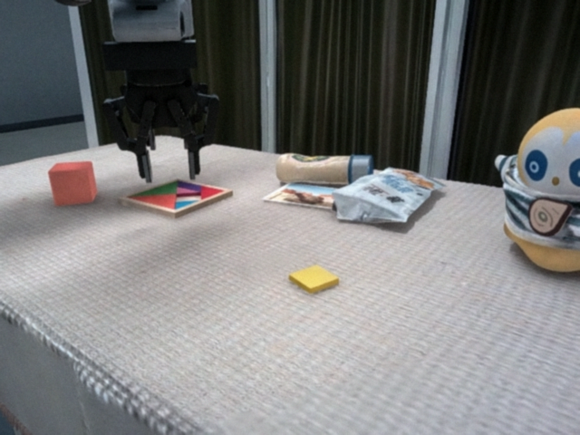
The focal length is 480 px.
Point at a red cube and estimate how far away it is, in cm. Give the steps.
Location: (73, 182)
Opposite edges: (50, 185), (94, 180)
Apparent size = sqrt((94 - 50)**2 + (185 - 180)**2) = 44 px
Physical size ~ 6.3 cm
Distance from the camera = focal length * physical size / apparent size = 480 * 6.3 / 44 = 68.7 cm
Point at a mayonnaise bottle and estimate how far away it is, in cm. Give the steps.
Location: (286, 170)
Opposite edges: (276, 167), (347, 169)
Apparent size = sqrt((347 - 276)**2 + (169 - 167)**2) = 71 px
Physical size ~ 11.7 cm
Distance from the camera = focal length * physical size / apparent size = 480 * 11.7 / 71 = 79.1 cm
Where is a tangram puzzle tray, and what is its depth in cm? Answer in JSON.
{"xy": [201, 203], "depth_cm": 68.1}
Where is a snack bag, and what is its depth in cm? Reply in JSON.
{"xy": [390, 197], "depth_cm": 63.2}
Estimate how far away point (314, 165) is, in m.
0.759
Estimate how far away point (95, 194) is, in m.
0.743
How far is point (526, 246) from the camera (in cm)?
48.4
